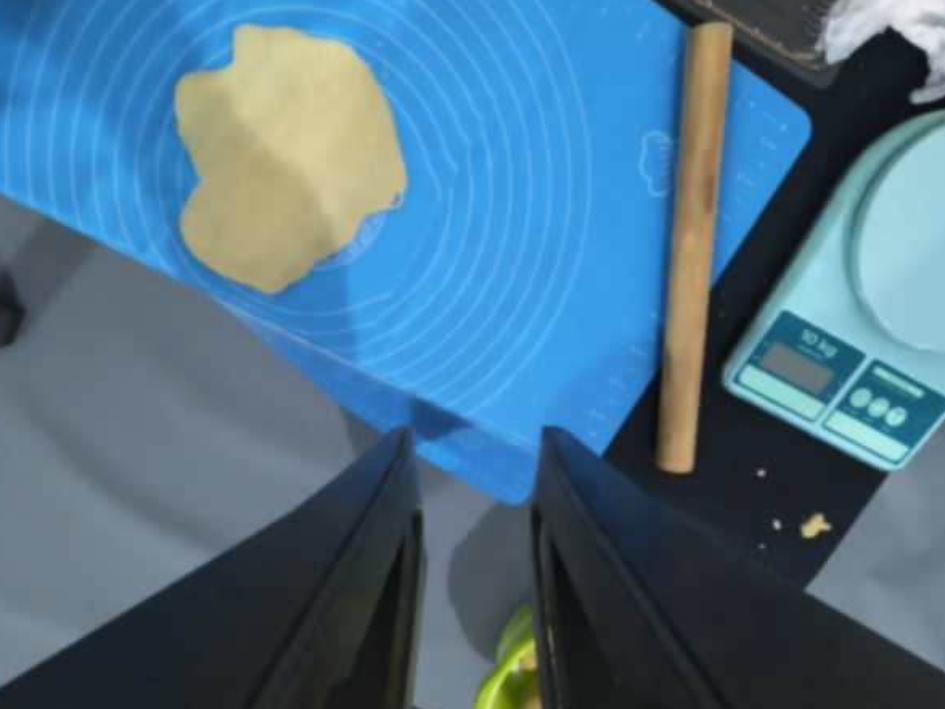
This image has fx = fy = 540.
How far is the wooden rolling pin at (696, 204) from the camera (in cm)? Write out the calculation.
Actual size ≈ 27.4 cm
Edges: (677, 472), (710, 24)
Apparent size = √((710 - 677)² + (472 - 24)²) = 449 px
Distance from the camera = focal length · actual size / apparent size = 540 · 27.4 / 449 = 33.0 cm
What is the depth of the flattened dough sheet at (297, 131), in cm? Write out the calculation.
Actual size ≈ 14.7 cm
Edges: (180, 220), (372, 75)
Apparent size = √((372 - 180)² + (220 - 75)²) = 241 px
Distance from the camera = focal length · actual size / apparent size = 540 · 14.7 / 241 = 32.9 cm
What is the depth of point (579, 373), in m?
0.37
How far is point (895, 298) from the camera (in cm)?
34.2
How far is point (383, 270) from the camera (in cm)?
35.0
